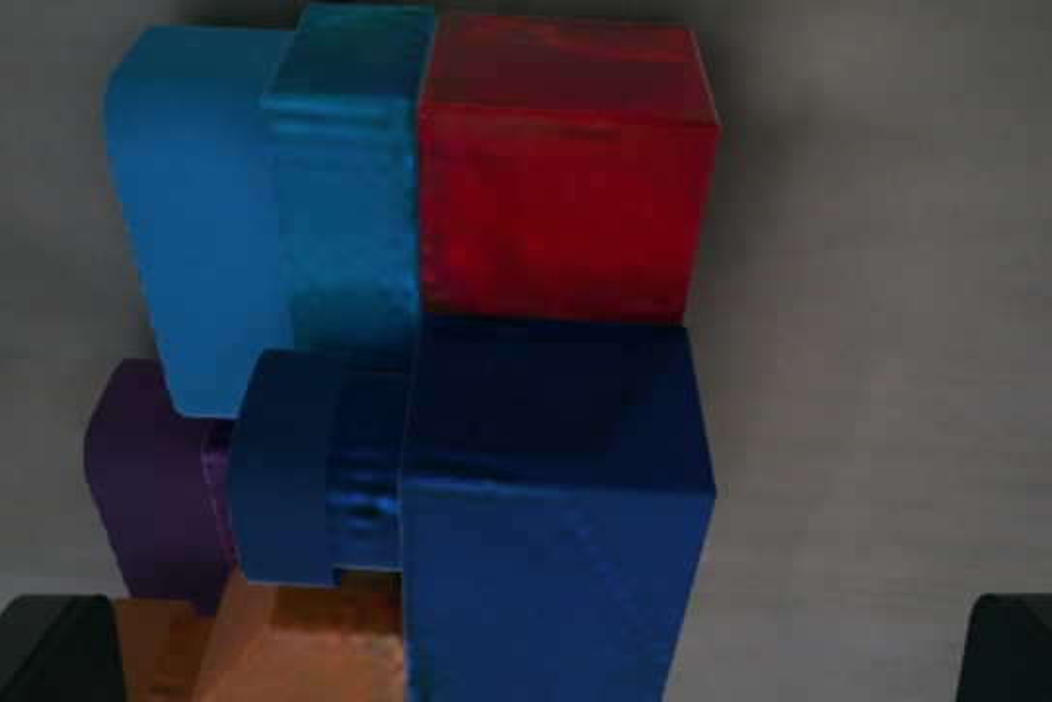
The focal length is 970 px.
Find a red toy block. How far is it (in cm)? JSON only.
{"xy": [517, 129], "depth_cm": 11.8}
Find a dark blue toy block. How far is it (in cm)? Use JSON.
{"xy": [480, 496], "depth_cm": 11.4}
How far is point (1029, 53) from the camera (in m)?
0.142
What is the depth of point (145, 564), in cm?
17.9
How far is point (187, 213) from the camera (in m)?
0.129
